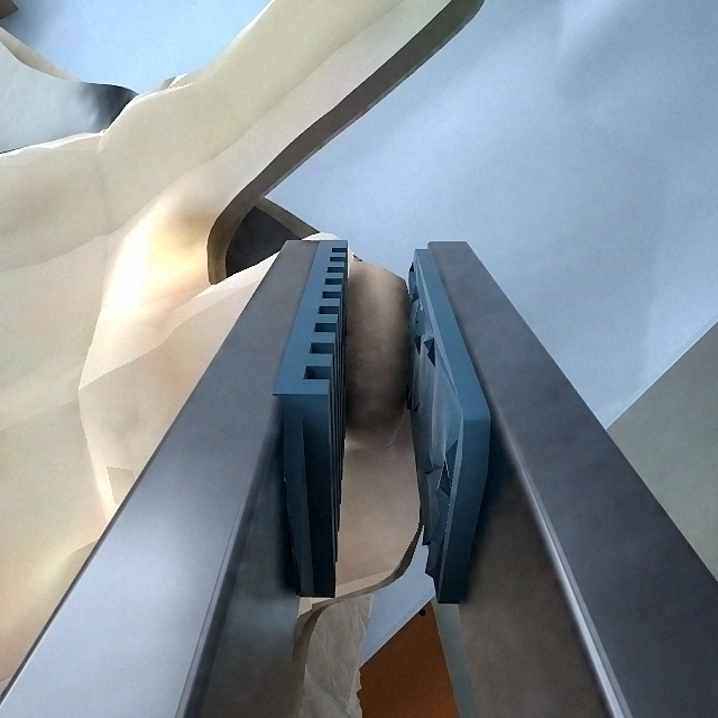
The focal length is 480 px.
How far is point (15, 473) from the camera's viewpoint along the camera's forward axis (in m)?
0.121

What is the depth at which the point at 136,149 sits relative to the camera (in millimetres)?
152

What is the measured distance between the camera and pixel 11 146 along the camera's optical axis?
18.8cm

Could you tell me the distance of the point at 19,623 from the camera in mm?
110

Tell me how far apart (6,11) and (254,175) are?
1.297 ft

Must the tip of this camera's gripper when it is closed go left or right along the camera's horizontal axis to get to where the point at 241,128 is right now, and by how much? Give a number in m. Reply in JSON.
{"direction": "left", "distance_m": 0.036}

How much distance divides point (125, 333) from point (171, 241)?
0.032 metres

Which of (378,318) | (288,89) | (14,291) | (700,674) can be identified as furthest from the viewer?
(14,291)

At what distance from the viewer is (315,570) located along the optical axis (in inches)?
1.76

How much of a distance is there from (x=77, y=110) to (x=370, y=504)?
0.625 feet

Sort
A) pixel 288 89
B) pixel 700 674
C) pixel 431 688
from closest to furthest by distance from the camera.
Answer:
1. pixel 700 674
2. pixel 288 89
3. pixel 431 688

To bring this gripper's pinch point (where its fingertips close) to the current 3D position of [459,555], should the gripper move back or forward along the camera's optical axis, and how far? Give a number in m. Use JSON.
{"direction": "back", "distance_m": 0.035}

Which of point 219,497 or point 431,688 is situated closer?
point 219,497

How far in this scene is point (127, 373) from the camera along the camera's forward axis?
111 mm

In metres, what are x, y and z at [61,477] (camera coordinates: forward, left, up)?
(0.116, 0.073, -0.029)

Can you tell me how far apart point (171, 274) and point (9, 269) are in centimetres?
7.2

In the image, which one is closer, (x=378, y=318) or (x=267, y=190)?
(x=378, y=318)

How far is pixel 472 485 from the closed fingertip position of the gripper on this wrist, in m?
0.043

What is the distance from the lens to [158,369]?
0.109 m

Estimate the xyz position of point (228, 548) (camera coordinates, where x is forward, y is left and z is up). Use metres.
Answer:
(0.023, 0.006, -0.009)

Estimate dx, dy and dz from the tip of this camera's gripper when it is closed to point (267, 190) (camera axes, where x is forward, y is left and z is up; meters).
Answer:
(0.061, 0.029, 0.041)

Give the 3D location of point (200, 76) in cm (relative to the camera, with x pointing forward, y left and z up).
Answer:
(15.2, 5.1, 9.0)

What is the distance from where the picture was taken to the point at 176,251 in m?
0.132

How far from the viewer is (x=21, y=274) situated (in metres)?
0.154

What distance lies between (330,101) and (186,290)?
0.198ft

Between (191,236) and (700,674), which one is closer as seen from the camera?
(700,674)

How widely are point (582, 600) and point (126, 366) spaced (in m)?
0.112
